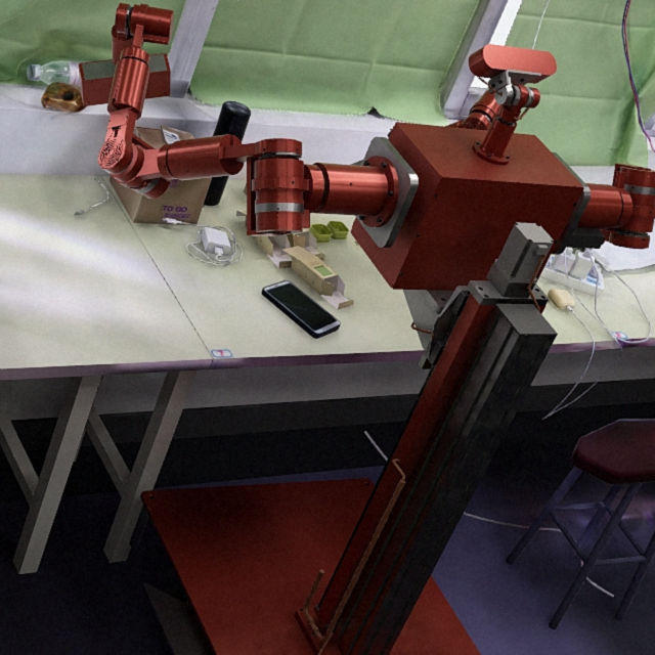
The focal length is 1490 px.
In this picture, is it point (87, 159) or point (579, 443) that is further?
point (579, 443)

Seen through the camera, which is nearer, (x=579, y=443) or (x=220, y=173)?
(x=220, y=173)

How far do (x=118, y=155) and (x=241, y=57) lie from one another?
30.07 inches

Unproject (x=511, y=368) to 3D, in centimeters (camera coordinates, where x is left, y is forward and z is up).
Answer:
(-30.2, 244.9, -6.8)

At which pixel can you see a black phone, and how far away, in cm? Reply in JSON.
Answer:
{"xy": [289, 298], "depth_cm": 288.4}

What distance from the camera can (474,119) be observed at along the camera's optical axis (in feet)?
9.303

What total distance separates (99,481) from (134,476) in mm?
336

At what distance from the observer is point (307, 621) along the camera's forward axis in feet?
9.446

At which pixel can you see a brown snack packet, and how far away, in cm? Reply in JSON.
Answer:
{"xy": [71, 100], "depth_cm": 289.4}

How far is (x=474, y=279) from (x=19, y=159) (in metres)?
0.955

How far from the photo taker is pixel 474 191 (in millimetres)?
2440

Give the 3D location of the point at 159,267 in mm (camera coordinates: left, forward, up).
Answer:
(321, 2840, 114)

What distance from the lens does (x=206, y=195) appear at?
120.95 inches

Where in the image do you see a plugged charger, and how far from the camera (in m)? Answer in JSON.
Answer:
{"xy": [581, 261], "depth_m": 3.302}

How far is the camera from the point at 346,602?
273.5 centimetres

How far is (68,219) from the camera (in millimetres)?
2867

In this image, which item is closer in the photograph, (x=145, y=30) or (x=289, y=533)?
(x=145, y=30)

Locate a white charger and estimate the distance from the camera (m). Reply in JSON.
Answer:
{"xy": [213, 246], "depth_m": 2.935}

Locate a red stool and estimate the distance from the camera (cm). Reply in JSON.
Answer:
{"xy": [630, 448], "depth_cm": 338.8}

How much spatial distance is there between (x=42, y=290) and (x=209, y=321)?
310mm

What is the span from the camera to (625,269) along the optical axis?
352.5cm

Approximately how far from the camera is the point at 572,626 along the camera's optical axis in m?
3.597
